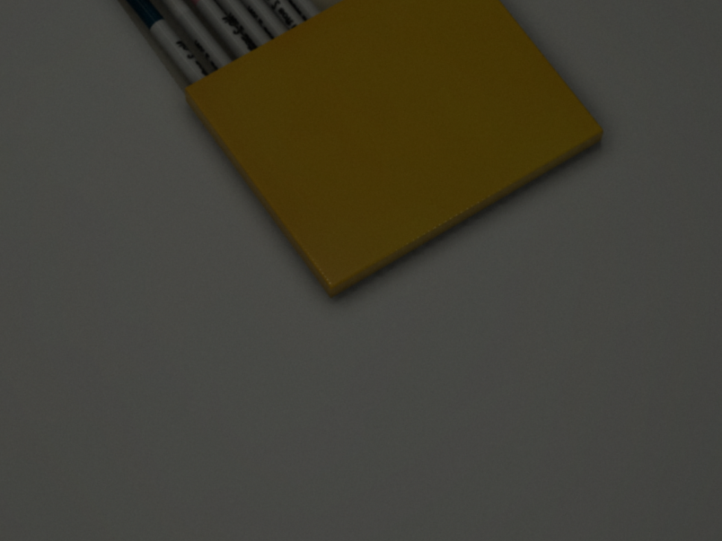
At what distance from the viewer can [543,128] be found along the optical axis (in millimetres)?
754

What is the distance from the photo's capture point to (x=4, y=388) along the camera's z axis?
71.8cm

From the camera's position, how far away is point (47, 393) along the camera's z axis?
718 millimetres

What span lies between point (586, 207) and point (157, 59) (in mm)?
171

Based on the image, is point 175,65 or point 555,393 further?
point 175,65

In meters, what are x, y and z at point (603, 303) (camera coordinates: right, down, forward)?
(0.088, 0.012, 0.737)

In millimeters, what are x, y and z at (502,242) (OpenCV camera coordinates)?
(52, -10, 746)

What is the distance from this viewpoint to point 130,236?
74.2cm

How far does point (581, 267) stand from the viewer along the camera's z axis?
74.3 cm

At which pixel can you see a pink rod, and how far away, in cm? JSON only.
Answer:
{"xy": [233, 43], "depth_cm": 76.6}

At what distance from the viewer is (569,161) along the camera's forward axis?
0.760m

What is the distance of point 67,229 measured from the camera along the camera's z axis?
2.437 feet

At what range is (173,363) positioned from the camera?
723mm

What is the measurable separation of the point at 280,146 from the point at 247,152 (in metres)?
0.012

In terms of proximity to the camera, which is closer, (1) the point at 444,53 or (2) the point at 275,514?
(2) the point at 275,514

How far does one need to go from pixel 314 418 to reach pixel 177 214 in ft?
0.305

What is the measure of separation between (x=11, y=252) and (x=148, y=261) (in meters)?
0.049
